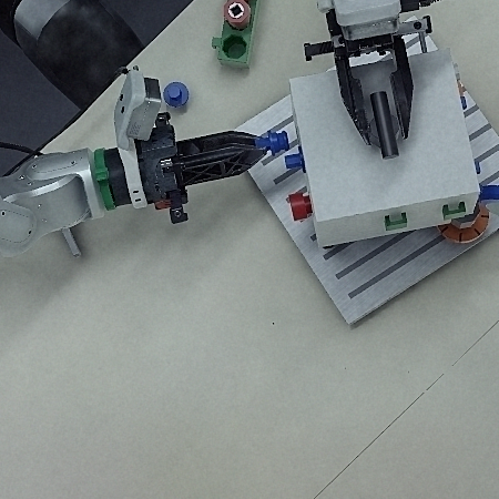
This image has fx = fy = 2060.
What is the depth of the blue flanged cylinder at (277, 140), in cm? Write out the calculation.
True size ≈ 2.6 cm
Opposite edges: (258, 146), (288, 138)
Size in the image = √((288 - 258)² + (146 - 138)²) = 31 px
Distance = focal length · true size / size in the image = 2060 · 2.6 / 31 = 172.8 cm
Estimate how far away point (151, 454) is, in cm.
180.5
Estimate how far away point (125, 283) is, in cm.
183.5
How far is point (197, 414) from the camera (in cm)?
180.5
